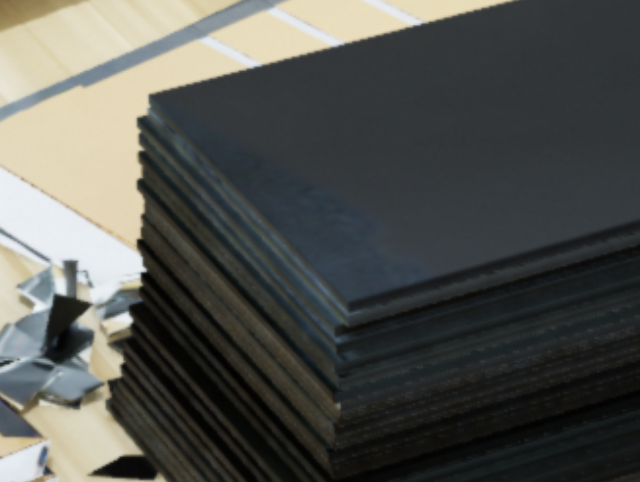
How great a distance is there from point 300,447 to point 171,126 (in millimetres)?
177

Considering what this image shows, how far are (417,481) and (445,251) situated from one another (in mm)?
127

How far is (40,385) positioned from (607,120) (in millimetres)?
353

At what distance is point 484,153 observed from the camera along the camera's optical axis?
85.43 inches

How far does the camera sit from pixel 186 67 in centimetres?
264.3

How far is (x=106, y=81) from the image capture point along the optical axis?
263.1cm

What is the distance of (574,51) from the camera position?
2.256 meters

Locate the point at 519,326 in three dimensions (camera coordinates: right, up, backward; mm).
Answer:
(94, -40, -2098)

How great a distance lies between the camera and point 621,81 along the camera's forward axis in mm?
2229

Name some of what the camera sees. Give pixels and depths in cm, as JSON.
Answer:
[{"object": "gray tape scraps", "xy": [63, 349], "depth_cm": 238.1}]

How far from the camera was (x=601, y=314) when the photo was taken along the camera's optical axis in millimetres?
2117

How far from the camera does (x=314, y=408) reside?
2.123 meters

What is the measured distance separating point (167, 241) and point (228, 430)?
106 mm

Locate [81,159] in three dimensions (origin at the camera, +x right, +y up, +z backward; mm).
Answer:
(-137, 47, -2552)

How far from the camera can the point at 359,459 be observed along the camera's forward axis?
2138 mm
